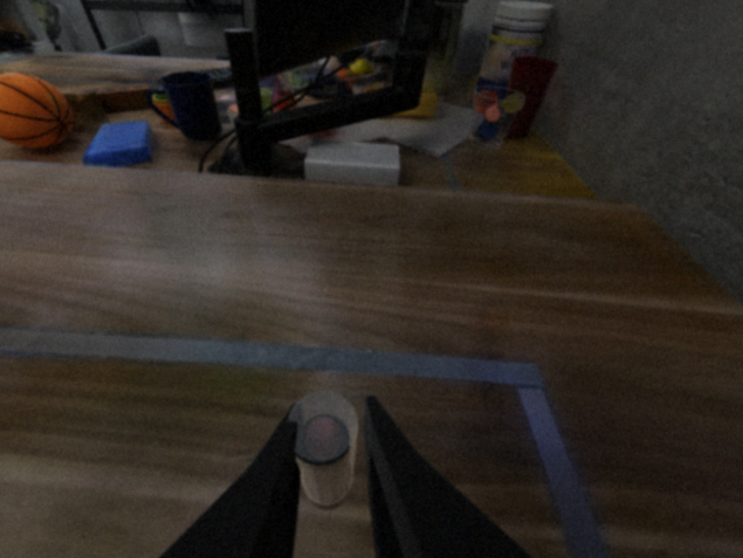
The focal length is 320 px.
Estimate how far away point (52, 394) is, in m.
0.223
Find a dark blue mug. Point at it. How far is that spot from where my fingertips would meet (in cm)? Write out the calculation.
Where the fingertips would meet: pixel (333, 415), depth ~ 10.3 cm
Dark blue mug: pixel (202, 111), depth ~ 57.2 cm
Ahead = object depth - fingertip depth = 57.2 - 10.3 = 46.9 cm
Right of the fingertips ~ -25.1 cm
Down from the fingertips ~ -28.4 cm
Total distance = sqrt(ahead**2 + right**2 + down**2) = sqrt(46.9**2 + (-25.1)**2 + (-28.4)**2) = 60.3 cm
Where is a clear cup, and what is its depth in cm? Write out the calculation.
Pixel: (485, 103)
Opposite edges: (493, 150), (500, 86)
Size in pixels = sqrt((500 - 493)**2 + (150 - 86)**2) = 64 px
Real size ~ 11.8 cm
Depth = focal length * real size / size in pixels = 320 * 11.8 / 64 = 59.0 cm
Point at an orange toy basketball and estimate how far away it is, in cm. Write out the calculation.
Pixel: (28, 122)
Opposite edges: (8, 142), (39, 79)
Size in pixels = sqrt((39 - 8)**2 + (142 - 79)**2) = 70 px
Real size ~ 11.4 cm
Depth = focal length * real size / size in pixels = 320 * 11.4 / 70 = 52.1 cm
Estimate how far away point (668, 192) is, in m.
0.401
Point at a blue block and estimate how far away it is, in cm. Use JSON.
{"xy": [118, 143], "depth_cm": 54.1}
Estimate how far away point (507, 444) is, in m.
0.209
